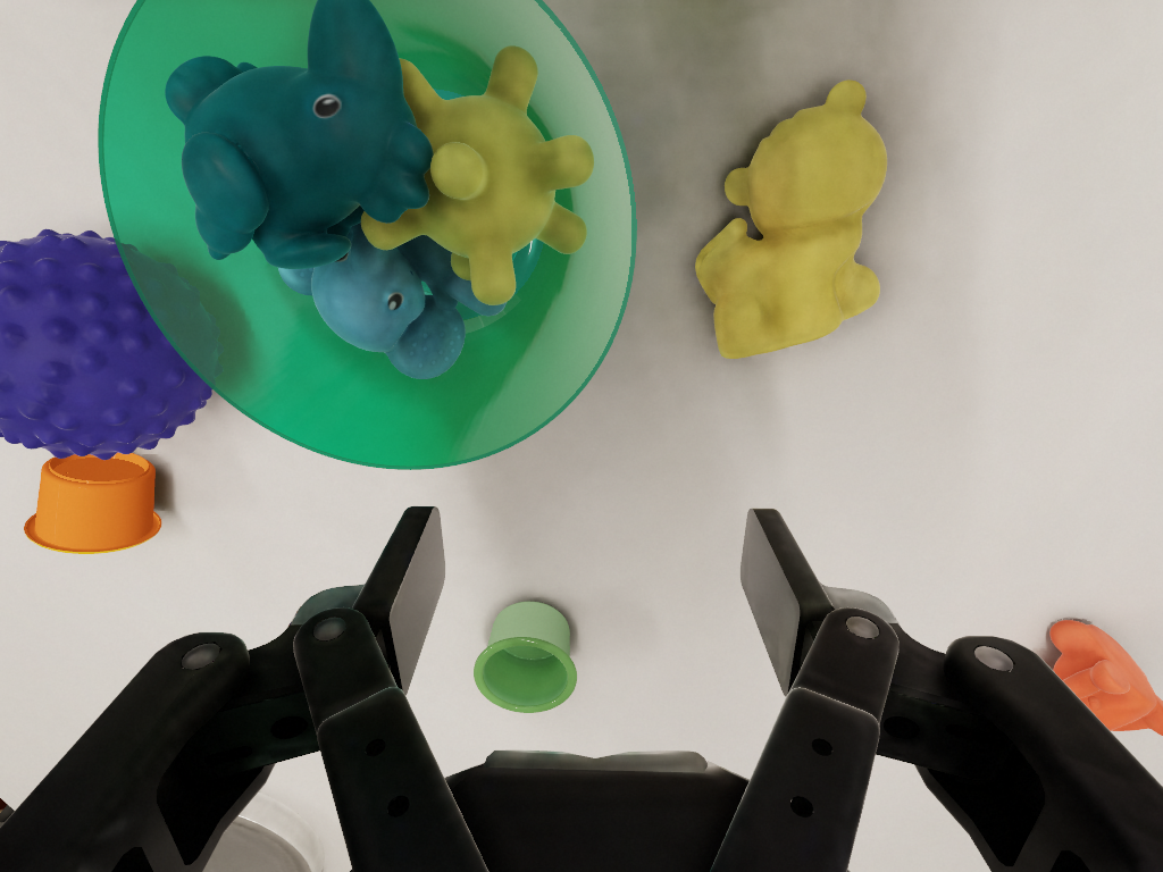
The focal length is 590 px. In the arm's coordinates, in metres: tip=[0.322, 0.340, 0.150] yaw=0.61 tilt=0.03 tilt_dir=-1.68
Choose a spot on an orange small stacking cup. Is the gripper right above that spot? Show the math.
Orange small stacking cup: at (92, 501)
Spot straight below the gripper: (592, 354)
Gap right in the picture ~ -0.224 m
Gap up in the picture ~ -0.056 m
Picture right, in the arm's axes = (cos(yaw), sin(yaw)) = (cos(0.61), sin(0.61)) = (0.820, 0.573)
Picture up, in the arm's axes = (-sin(yaw), cos(yaw)) = (-0.573, 0.820)
Move = gap right * picture right + gap up * picture up = -0.224 * (0.820, 0.573) + (-0.056) * (-0.573, 0.820) = (-0.152, -0.174) m
Target = tip + move = (0.322, 0.340) + (-0.152, -0.174) = (0.170, 0.166) m
Length of the move = sqrt((-0.152)**2 + (-0.174)**2) = 0.231 m
Lined up (within 0.02 m)? 0.231 >= 0.02, so no
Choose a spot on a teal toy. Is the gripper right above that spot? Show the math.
Teal toy: at (293, 166)
Spot straight below the gripper: (592, 354)
Gap right in the picture ~ -0.078 m
Gap up in the picture ~ 0.082 m
Picture right, in the arm's axes = (cos(yaw), sin(yaw)) = (cos(0.61), sin(0.61)) = (0.820, 0.573)
Picture up, in the arm's axes = (-sin(yaw), cos(yaw)) = (-0.573, 0.820)
Move = gap right * picture right + gap up * picture up = -0.078 * (0.820, 0.573) + 0.082 * (-0.573, 0.820) = (-0.111, 0.023) m
Target = tip + move = (0.322, 0.340) + (-0.111, 0.023) = (0.211, 0.363) m
Length of the move = sqrt((-0.111)**2 + 0.023**2) = 0.113 m
Lined up (within 0.02 m)? 0.113 >= 0.02, so no
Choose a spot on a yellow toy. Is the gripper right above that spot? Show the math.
Yellow toy: at (795, 202)
Spot straight below the gripper: (592, 354)
Gap right in the picture ~ 0.072 m
Gap up in the picture ~ 0.068 m
Picture right, in the arm's axes = (cos(yaw), sin(yaw)) = (cos(0.61), sin(0.61)) = (0.820, 0.573)
Picture up, in the arm's axes = (-sin(yaw), cos(yaw)) = (-0.573, 0.820)
Move = gap right * picture right + gap up * picture up = 0.072 * (0.820, 0.573) + 0.068 * (-0.573, 0.820) = (0.020, 0.097) m
Target = tip + move = (0.322, 0.340) + (0.020, 0.097) = (0.342, 0.437) m
Length of the move = sqrt(0.020**2 + 0.097**2) = 0.099 m
Lined up (within 0.02 m)? 0.099 >= 0.02, so no
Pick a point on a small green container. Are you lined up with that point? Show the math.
Small green container: at (524, 655)
Spot straight below the gripper: (592, 354)
Gap right in the picture ~ -0.040 m
Gap up in the picture ~ -0.183 m
Picture right, in the arm's axes = (cos(yaw), sin(yaw)) = (cos(0.61), sin(0.61)) = (0.820, 0.573)
Picture up, in the arm's axes = (-sin(yaw), cos(yaw)) = (-0.573, 0.820)
Move = gap right * picture right + gap up * picture up = -0.040 * (0.820, 0.573) + (-0.183) * (-0.573, 0.820) = (0.072, -0.173) m
Target = tip + move = (0.322, 0.340) + (0.072, -0.173) = (0.394, 0.167) m
Length of the move = sqrt(0.072**2 + (-0.173)**2) = 0.187 m
Lined up (within 0.02 m)? 0.187 >= 0.02, so no
